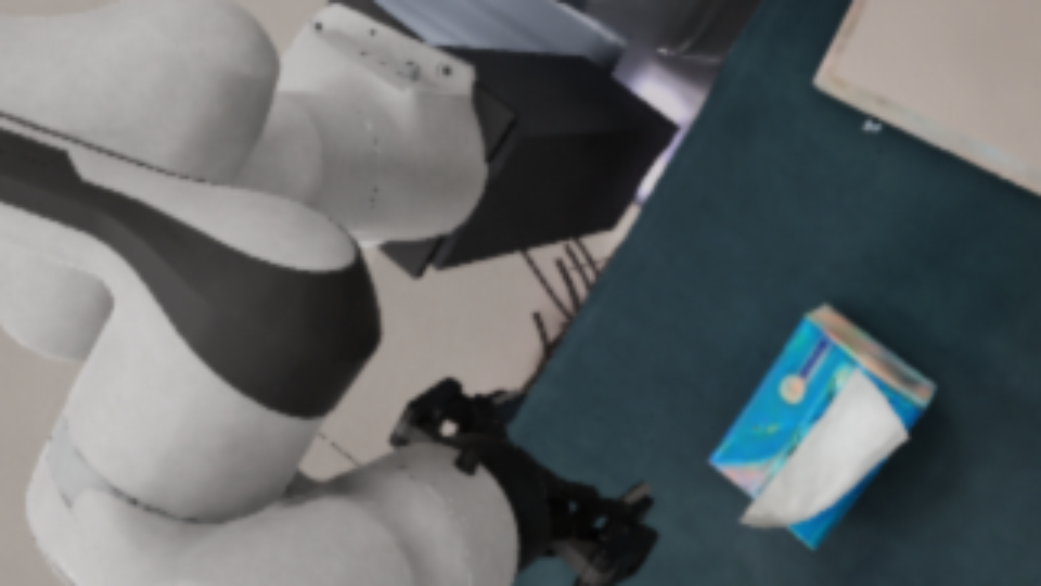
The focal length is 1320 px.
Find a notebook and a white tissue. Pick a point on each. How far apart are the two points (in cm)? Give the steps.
Notebook: at (1013, 83), depth: about 91.4 cm
White tissue: at (873, 421), depth: about 88.3 cm
Gap across the image: about 25.2 cm
Depth gap = 91.4 - 88.3 = 3.1 cm
Distance = sqrt(gap across the image^2 + depth gap^2) = sqrt(25.2^2 + 3.1^2) = 25.4 cm
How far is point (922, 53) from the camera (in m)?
0.938
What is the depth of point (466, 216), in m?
1.098
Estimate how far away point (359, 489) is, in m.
0.553
